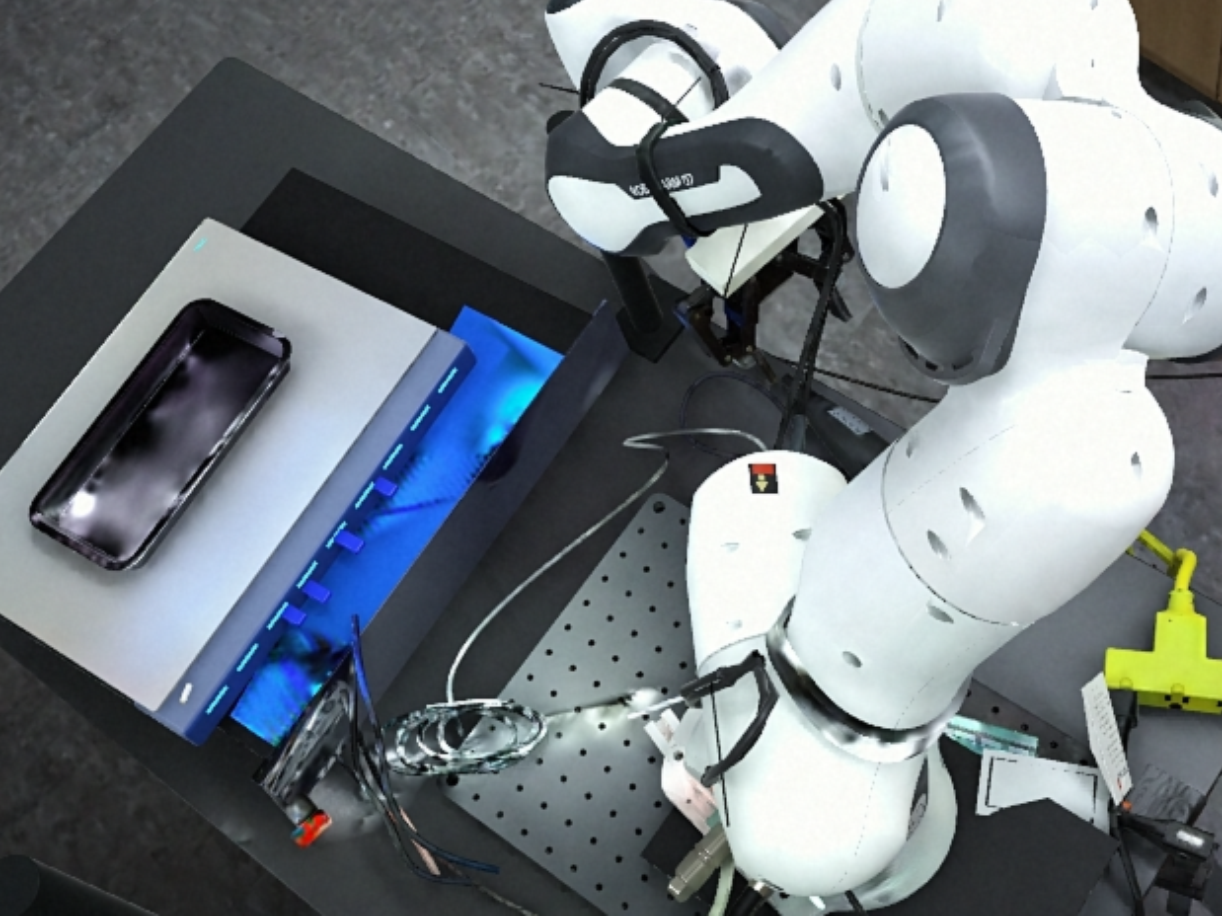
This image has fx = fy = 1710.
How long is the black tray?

About 0.24 m.

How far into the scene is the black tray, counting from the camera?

About 1.39 m.

